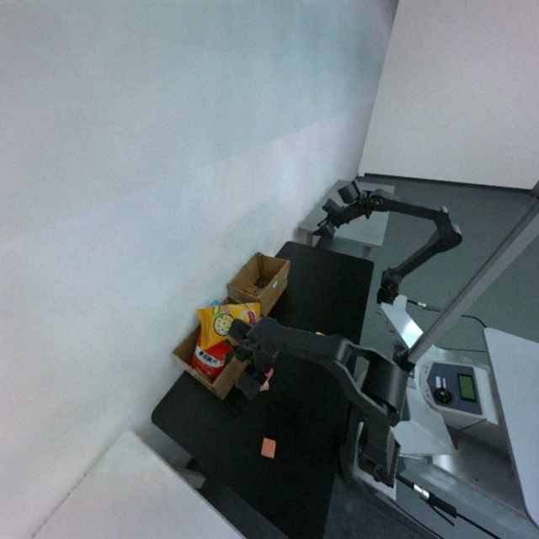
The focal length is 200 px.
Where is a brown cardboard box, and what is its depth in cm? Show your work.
Pixel: (264, 266)
Edges: (242, 267), (282, 293)
Span in pixels = √((282 − 242)² + (293 − 267)²) = 48 px
Physical span ≈ 25.0 cm
Distance from the camera = focal length × physical span / span in pixels = 200 × 25.0 / 48 = 104.2 cm
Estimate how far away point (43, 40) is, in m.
0.283
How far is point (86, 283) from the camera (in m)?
0.413
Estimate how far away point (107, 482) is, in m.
0.511
